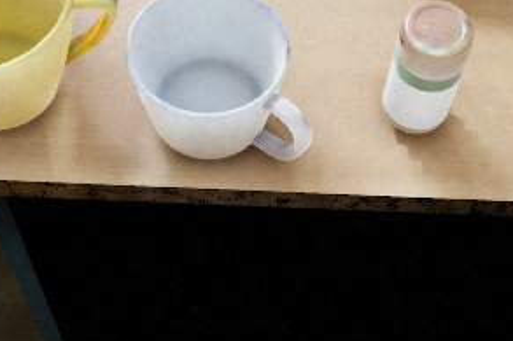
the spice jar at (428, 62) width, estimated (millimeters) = 46
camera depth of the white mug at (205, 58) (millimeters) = 794
